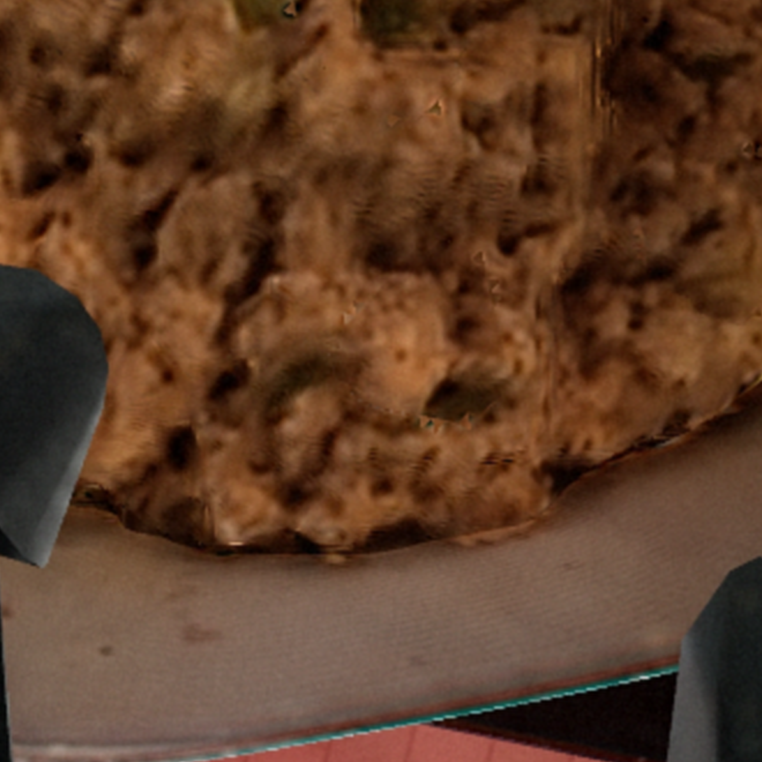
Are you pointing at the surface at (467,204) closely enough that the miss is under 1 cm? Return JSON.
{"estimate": false}
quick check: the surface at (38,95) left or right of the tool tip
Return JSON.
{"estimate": "left"}
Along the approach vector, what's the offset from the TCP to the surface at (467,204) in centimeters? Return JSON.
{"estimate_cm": 8.7}
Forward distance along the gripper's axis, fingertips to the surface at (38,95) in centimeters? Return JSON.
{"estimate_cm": 9.6}
